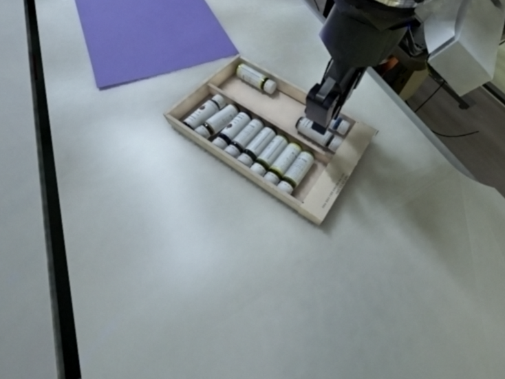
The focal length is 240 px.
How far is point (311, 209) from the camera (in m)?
0.315
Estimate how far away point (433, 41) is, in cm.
16.3
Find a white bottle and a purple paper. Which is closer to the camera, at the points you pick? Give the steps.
White bottle: pixel (277, 169), depth ≈ 34.1 cm
Purple paper: pixel (118, 20), depth ≈ 50.3 cm
Depths: 34.1 < 50.3
Closer: white bottle
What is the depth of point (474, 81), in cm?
15.8
